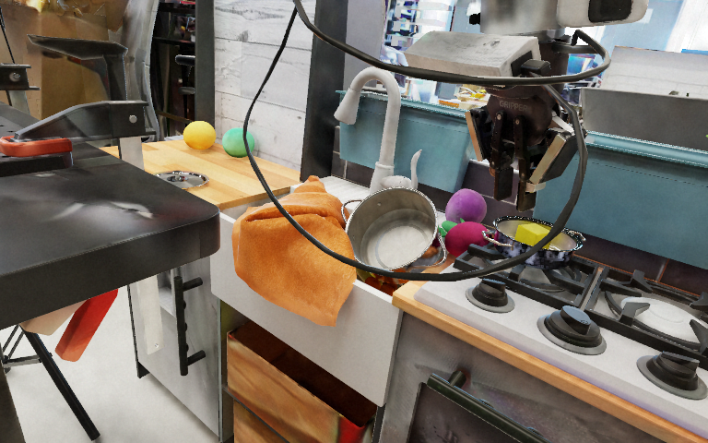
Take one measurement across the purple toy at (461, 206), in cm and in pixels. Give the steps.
Actual size ≈ 5.9 cm
Edge pixels: (446, 206), (486, 206)
Apparent size = 486 - 446 = 40 px
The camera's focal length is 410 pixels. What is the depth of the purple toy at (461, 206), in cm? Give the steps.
Depth = focal length × actual size / apparent size = 410 × 5.9 / 40 = 60.5 cm
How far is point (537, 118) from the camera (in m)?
0.392
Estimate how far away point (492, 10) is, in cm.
36.0
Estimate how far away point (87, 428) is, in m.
0.858
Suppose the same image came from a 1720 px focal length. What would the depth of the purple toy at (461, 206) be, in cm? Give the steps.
Depth = focal length × actual size / apparent size = 1720 × 5.9 / 40 = 253.7 cm
